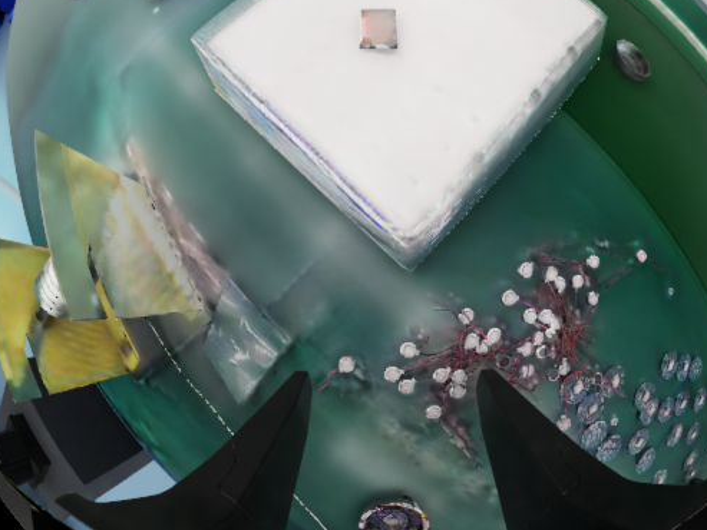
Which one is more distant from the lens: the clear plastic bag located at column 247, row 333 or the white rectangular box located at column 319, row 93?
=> clear plastic bag
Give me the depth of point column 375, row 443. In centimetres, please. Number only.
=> 15
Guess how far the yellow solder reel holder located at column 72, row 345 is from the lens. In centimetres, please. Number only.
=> 13
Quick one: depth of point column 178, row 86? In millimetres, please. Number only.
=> 177
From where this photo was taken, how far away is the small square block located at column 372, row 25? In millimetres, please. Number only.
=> 124
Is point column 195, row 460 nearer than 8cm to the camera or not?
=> No.
